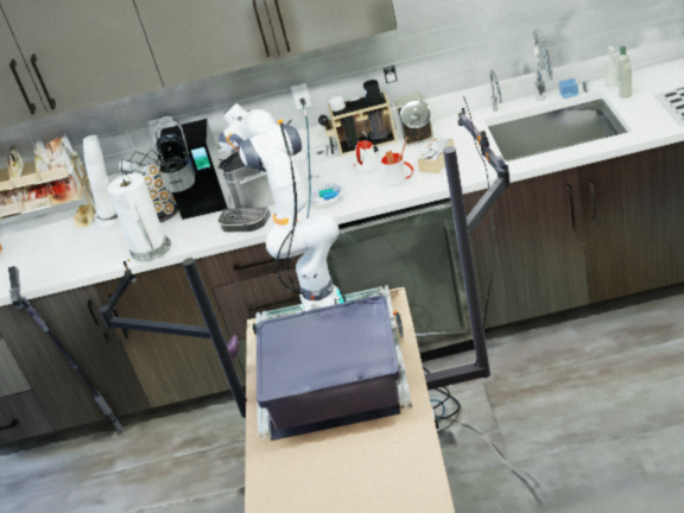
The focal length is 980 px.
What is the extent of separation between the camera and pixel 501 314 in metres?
4.309

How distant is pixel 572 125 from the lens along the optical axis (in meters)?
4.357

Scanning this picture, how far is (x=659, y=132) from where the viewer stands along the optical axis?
12.817 feet

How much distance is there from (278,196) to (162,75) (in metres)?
0.843

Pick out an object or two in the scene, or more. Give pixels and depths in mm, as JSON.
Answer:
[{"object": "tiered rack", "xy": [11, 179], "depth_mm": 4107}, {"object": "coffee machine", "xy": [189, 158], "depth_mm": 3968}, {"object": "cabinet door", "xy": [95, 342], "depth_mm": 4155}]

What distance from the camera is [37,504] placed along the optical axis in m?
4.209

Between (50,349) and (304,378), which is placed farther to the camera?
(50,349)

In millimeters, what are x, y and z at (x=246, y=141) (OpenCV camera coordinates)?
(-326, -390, 3334)

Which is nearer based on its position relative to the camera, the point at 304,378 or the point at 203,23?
the point at 304,378

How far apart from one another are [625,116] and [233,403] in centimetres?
212.2

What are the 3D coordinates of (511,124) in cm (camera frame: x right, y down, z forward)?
(74.7, -58.5, 431.9)

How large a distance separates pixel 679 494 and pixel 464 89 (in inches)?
75.41

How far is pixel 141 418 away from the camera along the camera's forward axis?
450.6cm

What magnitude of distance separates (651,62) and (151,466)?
2825mm

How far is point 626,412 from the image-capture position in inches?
154.13

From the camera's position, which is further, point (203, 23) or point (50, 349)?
point (50, 349)

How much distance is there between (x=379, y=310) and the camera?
327.6 cm

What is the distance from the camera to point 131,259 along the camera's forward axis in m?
3.988
